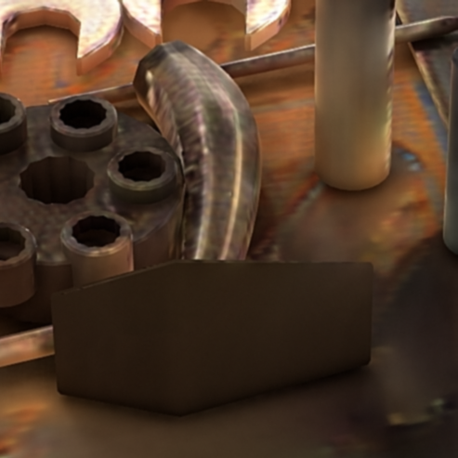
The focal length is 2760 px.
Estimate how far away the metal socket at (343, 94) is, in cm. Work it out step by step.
Actual span ≈ 1.8 cm
Opposite edges: (314, 94), (392, 95)
Span in the image = √((392 - 314)² + (95 - 94)²) = 78 px
Depth = focal length · actual span / span in the image = 2760 · 1.8 / 78 = 63.7 cm
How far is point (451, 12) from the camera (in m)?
0.694
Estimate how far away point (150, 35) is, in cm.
69.0
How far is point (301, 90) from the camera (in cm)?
67.7
